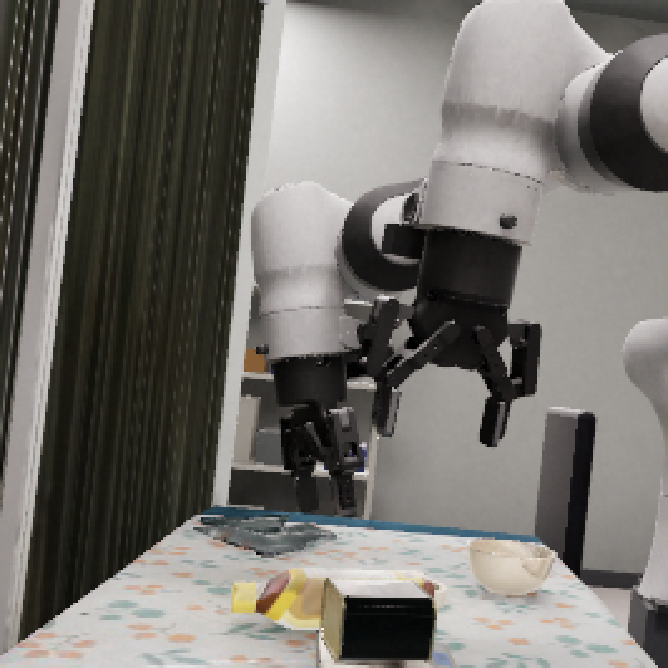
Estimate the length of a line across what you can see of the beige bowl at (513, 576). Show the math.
Physical span ≈ 10.4 cm
Edges: (470, 568), (551, 568)
Apparent span = 551 − 470 = 81 px
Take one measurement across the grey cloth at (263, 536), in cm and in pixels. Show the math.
Physical span ≈ 19.2 cm
Edges: (209, 536), (335, 536)
Apparent span = 335 − 209 = 126 px
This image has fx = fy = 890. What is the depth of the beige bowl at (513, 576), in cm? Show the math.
Distance = focal length × physical span / apparent span = 890 × 10.4 / 81 = 114.3 cm
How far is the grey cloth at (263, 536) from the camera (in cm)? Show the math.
Distance = focal length × physical span / apparent span = 890 × 19.2 / 126 = 135.6 cm
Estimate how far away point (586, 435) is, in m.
2.246
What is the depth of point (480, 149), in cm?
63.7
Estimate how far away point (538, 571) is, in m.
1.126
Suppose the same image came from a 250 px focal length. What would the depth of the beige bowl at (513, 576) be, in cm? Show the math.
Distance = focal length × physical span / apparent span = 250 × 10.4 / 81 = 32.1 cm
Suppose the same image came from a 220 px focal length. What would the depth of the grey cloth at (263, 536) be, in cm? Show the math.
Distance = focal length × physical span / apparent span = 220 × 19.2 / 126 = 33.5 cm
